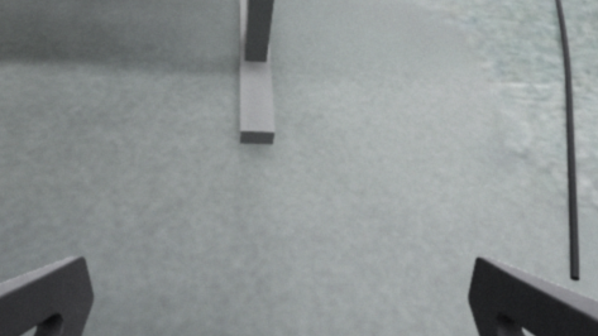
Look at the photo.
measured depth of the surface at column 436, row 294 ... 55.8 cm
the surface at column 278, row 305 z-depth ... 51.8 cm
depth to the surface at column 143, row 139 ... 61.9 cm
